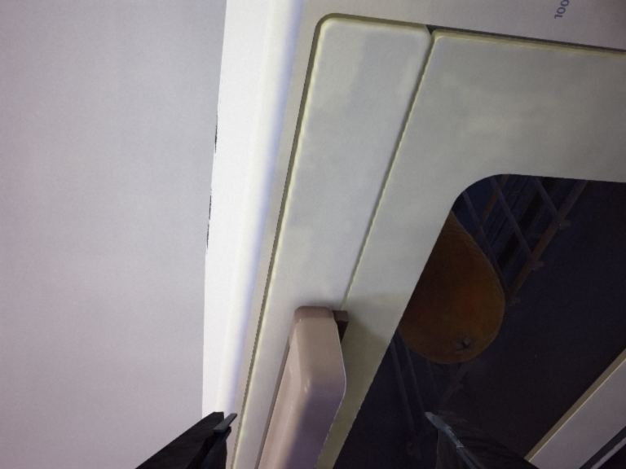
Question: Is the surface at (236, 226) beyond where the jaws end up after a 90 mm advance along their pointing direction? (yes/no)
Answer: No

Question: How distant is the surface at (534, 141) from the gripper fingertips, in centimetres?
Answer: 7.9 cm

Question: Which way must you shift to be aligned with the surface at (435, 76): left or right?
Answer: Right

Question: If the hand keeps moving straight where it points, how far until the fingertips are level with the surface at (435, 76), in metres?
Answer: 0.007 m

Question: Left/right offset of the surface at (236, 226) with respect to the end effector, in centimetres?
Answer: Left by 2.6 cm

